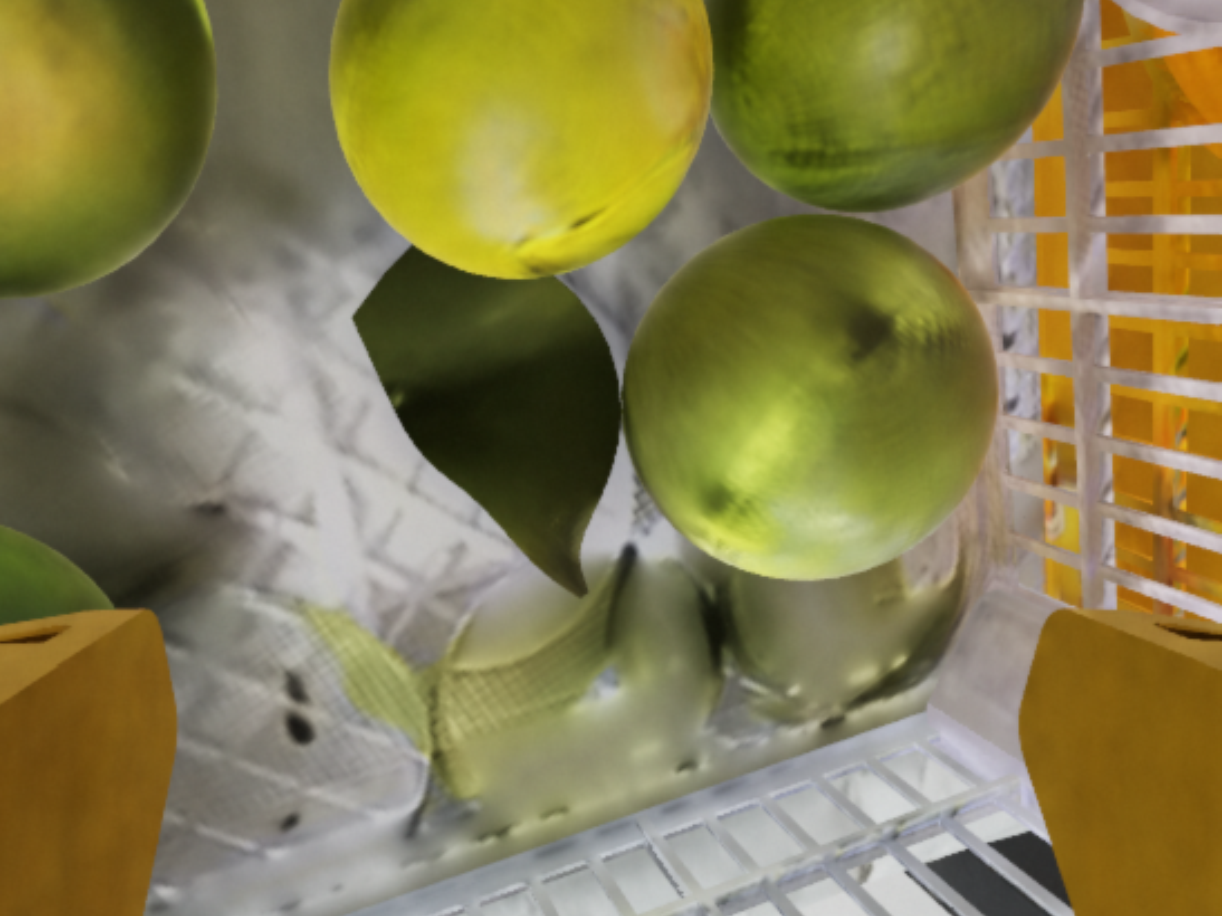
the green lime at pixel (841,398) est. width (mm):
57
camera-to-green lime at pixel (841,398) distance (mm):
154
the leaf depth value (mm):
200
